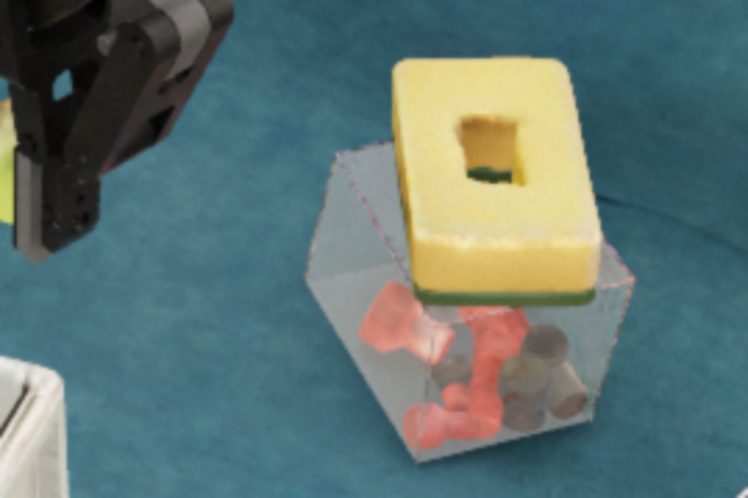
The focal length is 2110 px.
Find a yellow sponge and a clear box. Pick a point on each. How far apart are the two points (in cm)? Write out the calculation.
Yellow sponge: pixel (518, 226), depth ≈ 78.2 cm
Clear box: pixel (490, 357), depth ≈ 81.8 cm
Difference across the image ≈ 4.7 cm
Depth difference = 81.8 - 78.2 = 3.6 cm
Straight-line distance = √(difference across the image² + depth difference²) = √(4.7² + 3.6²) = 5.9 cm
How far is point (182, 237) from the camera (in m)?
0.94
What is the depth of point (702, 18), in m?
1.05
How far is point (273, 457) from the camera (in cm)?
85.4
